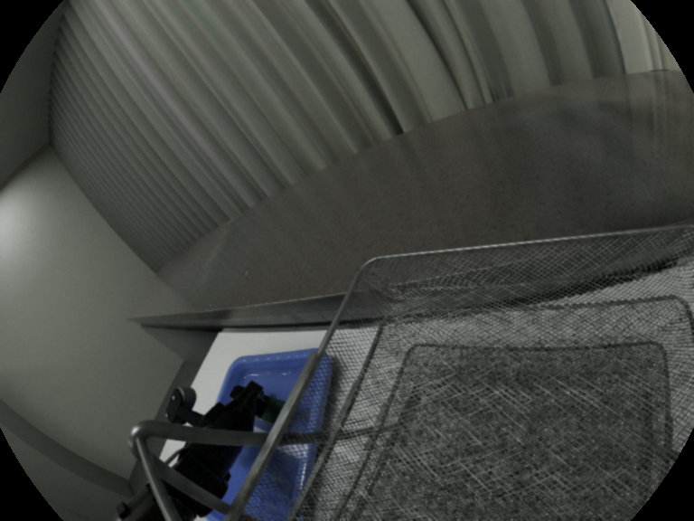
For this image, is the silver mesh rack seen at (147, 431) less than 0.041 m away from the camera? Nope.
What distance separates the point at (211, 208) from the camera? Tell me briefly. Looks like 1.278 m.
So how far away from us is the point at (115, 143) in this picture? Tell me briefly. Depth: 1.092 m.
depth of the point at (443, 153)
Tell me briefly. It's 0.494 m away.
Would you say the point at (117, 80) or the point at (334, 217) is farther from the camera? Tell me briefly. That's the point at (117, 80).
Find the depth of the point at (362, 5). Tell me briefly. That's 0.479 m.
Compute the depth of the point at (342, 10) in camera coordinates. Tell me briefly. The depth is 0.505 m.
